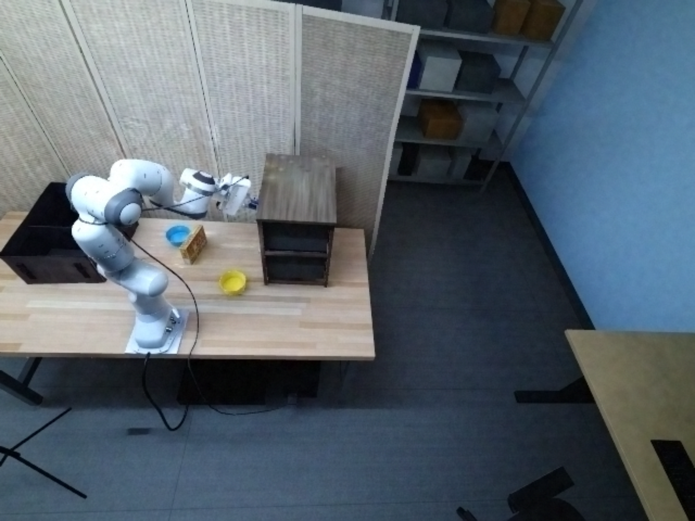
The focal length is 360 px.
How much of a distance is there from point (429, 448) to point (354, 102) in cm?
188.7

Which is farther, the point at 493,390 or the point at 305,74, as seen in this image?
the point at 493,390

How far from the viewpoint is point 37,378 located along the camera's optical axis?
6.878 feet

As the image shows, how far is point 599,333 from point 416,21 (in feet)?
7.369

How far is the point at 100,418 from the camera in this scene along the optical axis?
200.3 centimetres

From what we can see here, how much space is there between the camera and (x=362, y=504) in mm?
1891

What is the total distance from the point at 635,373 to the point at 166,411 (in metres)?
2.433

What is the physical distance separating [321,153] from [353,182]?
217 millimetres

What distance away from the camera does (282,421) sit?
209.8 centimetres

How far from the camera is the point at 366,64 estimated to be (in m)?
1.386

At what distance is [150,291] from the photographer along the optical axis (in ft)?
4.044

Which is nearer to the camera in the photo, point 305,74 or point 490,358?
point 305,74

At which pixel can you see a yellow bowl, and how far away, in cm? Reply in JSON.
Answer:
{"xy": [234, 278], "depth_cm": 174.2}

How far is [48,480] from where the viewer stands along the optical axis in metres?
1.806

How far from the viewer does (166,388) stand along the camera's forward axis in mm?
2143

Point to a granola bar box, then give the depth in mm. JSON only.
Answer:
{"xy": [197, 234], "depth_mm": 1745}

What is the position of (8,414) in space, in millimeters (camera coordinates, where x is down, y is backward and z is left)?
(830, -1966, 1832)

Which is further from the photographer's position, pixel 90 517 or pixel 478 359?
pixel 478 359

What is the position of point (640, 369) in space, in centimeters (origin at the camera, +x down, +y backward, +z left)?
(52.2, -174.1, -139.9)
